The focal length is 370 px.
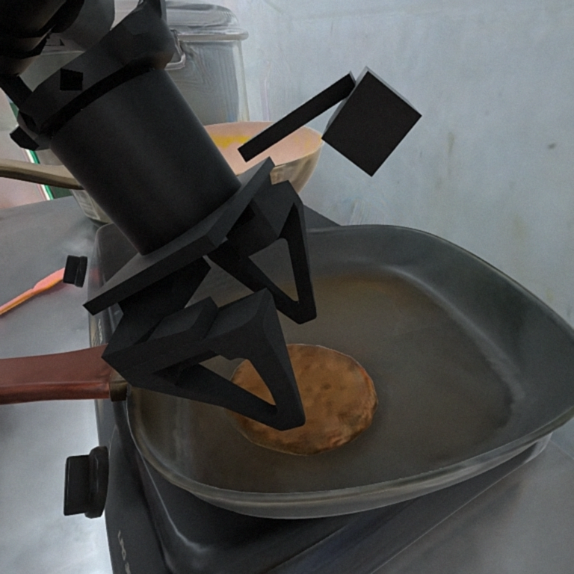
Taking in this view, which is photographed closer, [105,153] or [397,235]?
[105,153]

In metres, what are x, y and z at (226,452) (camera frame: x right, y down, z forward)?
(-0.033, 0.091, 0.203)

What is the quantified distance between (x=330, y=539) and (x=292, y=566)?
0.025 meters

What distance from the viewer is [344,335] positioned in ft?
0.910

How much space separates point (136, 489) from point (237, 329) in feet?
0.589

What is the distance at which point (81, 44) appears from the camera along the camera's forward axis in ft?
0.534

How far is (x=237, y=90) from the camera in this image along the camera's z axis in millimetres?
779

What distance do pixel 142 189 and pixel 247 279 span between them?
109 mm

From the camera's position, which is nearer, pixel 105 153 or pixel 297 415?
pixel 105 153

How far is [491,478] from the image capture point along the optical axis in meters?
0.283

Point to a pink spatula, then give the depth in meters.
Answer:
(54, 280), 0.654 meters

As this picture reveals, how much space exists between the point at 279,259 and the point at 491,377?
195mm

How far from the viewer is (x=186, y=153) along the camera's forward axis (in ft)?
0.470

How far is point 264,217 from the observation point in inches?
6.49

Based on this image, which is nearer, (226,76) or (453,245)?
(453,245)

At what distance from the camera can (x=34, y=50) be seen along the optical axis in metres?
0.154

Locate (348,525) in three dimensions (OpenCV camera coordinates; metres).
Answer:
(0.035, 0.134, 0.209)

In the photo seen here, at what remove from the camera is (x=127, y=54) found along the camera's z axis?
0.410 ft
